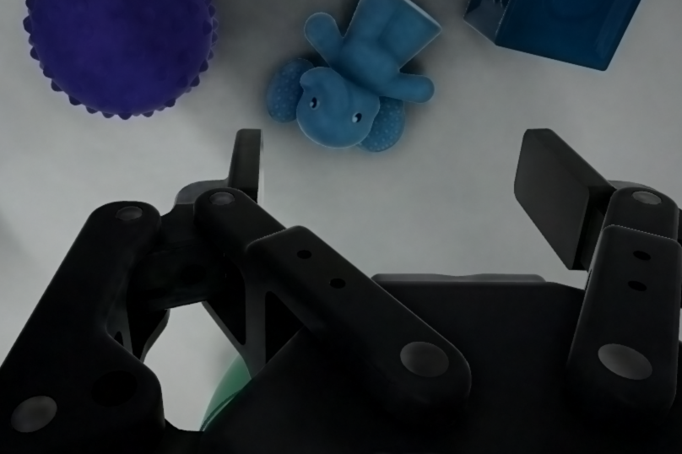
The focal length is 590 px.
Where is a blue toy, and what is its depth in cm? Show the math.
Pixel: (365, 56)
Edge pixels: (305, 36), (420, 103)
Span in the image = sqrt((420 - 305)**2 + (103 - 36)**2) = 133 px
Actual span ~ 6.8 cm
Depth = focal length * actual span / span in the image = 590 * 6.8 / 133 = 30.2 cm
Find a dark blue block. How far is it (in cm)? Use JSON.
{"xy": [560, 9], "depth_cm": 25.4}
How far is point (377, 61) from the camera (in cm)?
29.0
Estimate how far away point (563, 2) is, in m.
0.25
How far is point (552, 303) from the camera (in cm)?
9.3
